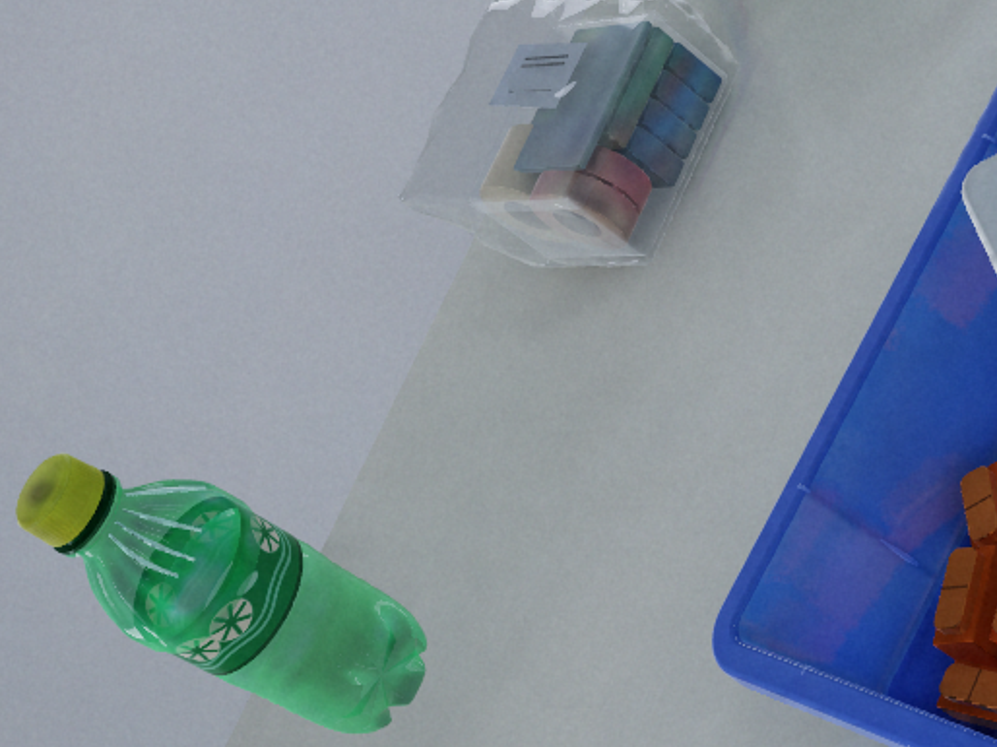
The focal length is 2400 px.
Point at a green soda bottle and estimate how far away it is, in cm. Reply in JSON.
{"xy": [204, 606], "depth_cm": 84.1}
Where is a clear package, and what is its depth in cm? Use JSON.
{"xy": [592, 165], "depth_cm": 93.6}
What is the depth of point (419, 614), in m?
0.94
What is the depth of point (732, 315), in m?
0.91
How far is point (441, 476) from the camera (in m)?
0.98
